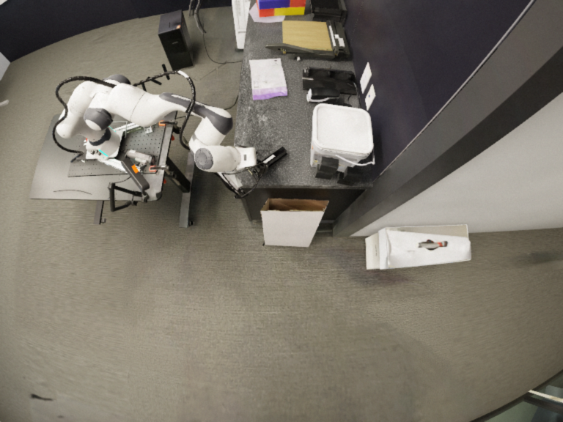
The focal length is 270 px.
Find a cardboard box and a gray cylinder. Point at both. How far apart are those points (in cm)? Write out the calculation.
Cardboard box: pixel (276, 213), depth ≈ 135.5 cm
Gray cylinder: pixel (146, 157), depth ≈ 120.4 cm
Gap across the image ≈ 69.5 cm
Depth gap = 135.5 - 120.4 = 15.1 cm
Total distance = sqrt(gap across the image^2 + depth gap^2) = sqrt(69.5^2 + 15.1^2) = 71.1 cm
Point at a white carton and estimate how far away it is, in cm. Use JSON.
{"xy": [420, 247], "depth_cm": 153.0}
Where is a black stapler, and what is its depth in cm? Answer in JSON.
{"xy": [278, 155], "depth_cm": 111.9}
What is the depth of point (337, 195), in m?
1.33
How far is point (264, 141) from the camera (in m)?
1.18
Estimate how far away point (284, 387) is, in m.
1.67
